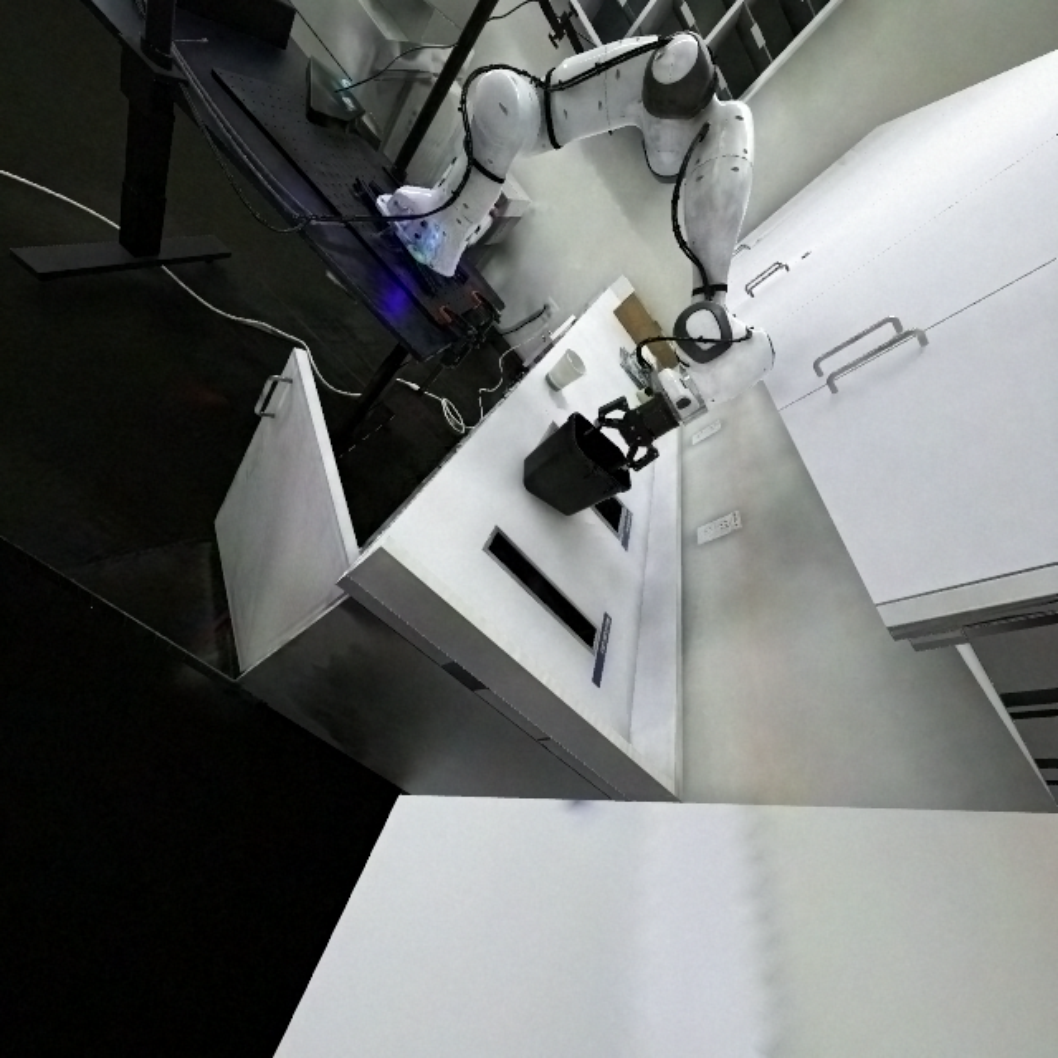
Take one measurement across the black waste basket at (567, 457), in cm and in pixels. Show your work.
Actual size ≈ 20.4 cm
Edges: (547, 504), (611, 439)
Size in pixels = √((611 − 547)² + (504 − 439)²) = 91 px
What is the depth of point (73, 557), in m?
0.916
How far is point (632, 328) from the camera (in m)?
2.148
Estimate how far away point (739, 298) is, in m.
1.277
